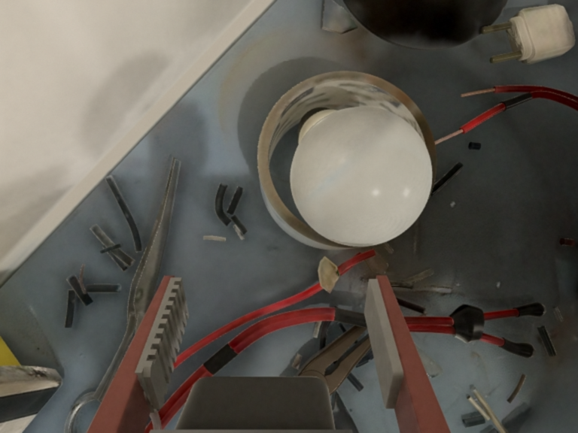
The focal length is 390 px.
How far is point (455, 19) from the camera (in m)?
0.227
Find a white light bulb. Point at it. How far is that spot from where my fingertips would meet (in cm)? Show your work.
Where the fingertips would meet: at (275, 295), depth: about 15.0 cm
White light bulb: at (342, 187), depth: about 14.0 cm
Forward = object depth - fingertip depth = 14.0 - 15.0 = -1.0 cm
Right of the fingertips: about 2.4 cm
Down from the fingertips: about -4.1 cm
Total distance = sqrt(forward^2 + right^2 + down^2) = sqrt((-1.0)^2 + 2.4^2 + (-4.1)^2) = 4.9 cm
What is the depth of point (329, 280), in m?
0.211
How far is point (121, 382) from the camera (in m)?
0.108
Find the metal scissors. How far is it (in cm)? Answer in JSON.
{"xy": [141, 289], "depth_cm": 21.1}
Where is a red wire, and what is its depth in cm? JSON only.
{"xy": [330, 269], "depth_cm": 21.1}
